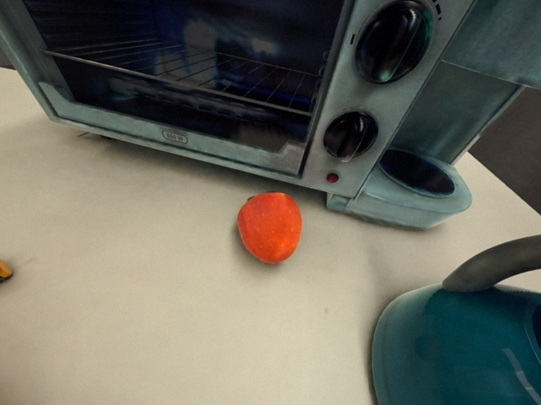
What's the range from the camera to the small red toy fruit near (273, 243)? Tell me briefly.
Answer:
Maybe 126 mm.
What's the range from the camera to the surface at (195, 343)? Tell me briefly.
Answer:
Maybe 120 mm.
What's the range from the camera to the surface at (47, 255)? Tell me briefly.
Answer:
Maybe 145 mm.
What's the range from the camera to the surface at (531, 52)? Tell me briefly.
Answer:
Maybe 96 mm.
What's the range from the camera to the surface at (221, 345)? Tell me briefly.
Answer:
Maybe 120 mm.
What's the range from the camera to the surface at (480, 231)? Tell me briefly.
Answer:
Maybe 217 mm.
